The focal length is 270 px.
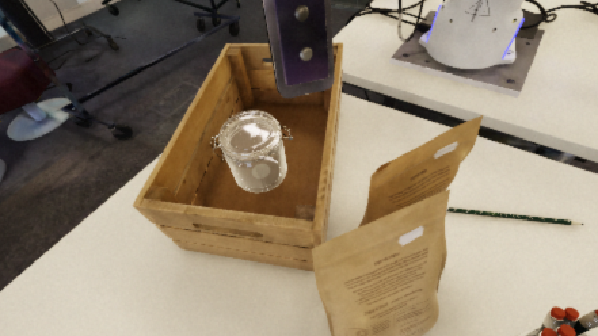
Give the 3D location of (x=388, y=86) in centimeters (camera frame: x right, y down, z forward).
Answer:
(18.5, -17.4, 59.0)

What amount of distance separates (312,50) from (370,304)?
236 millimetres

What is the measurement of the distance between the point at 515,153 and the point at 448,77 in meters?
0.201

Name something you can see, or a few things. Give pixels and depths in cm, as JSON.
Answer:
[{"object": "clear glass jar", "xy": [243, 132], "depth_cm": 40.7}, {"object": "brown paper bag", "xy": [397, 268], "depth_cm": 24.9}]

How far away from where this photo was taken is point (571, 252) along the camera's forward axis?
0.382 metres

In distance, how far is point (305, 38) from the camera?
88 millimetres

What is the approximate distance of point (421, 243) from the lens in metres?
0.250

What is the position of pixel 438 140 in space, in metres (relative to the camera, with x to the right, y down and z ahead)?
(0.129, -0.026, 0.265)

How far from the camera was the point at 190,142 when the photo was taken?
0.402m

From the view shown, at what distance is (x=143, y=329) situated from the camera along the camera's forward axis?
1.154 ft

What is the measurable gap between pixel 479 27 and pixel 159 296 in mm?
699

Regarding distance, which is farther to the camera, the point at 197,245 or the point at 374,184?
the point at 197,245

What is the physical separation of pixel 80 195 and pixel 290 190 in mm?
1502

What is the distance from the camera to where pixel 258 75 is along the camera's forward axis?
0.550m

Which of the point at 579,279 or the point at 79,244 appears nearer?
the point at 579,279

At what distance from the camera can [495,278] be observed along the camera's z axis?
368 mm

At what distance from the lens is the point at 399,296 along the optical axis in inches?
10.20

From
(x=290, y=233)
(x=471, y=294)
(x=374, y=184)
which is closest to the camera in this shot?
(x=374, y=184)
